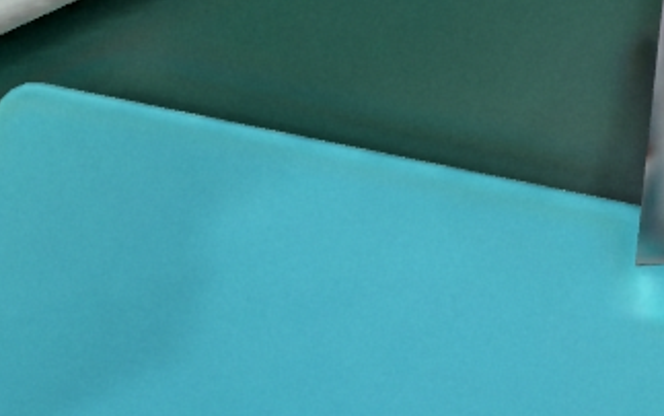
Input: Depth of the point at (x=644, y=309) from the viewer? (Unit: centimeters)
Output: About 20.5 cm
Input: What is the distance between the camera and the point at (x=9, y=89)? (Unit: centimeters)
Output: About 23.8 cm
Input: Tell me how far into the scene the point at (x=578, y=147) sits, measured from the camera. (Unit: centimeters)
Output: About 21.9 cm
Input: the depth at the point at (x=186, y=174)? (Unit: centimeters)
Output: About 22.0 cm
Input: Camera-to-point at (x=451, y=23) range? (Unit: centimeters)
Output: About 22.5 cm
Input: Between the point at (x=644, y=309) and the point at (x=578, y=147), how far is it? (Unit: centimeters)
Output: About 2.5 cm
